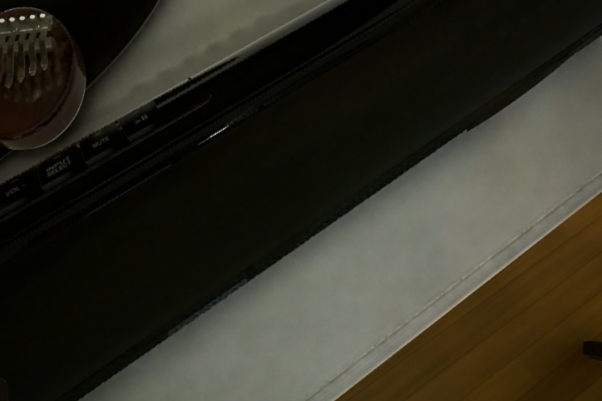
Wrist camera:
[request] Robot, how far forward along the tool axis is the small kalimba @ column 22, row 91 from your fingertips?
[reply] Around 12.0 centimetres to go.
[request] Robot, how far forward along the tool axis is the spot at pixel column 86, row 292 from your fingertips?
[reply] Around 4.2 centimetres to go.
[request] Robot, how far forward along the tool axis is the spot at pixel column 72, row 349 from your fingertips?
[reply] Around 4.6 centimetres to go.
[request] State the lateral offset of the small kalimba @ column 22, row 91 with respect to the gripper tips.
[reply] Something like 12.6 centimetres to the left.
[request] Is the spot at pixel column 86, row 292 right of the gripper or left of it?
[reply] For the spot at pixel column 86, row 292, it's left.
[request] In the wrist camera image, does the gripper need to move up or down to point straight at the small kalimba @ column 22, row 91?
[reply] Up.
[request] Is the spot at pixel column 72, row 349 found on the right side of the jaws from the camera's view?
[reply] no
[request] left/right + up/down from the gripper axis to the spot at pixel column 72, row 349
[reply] The gripper should go 6.4 centimetres to the left and 1.2 centimetres down.
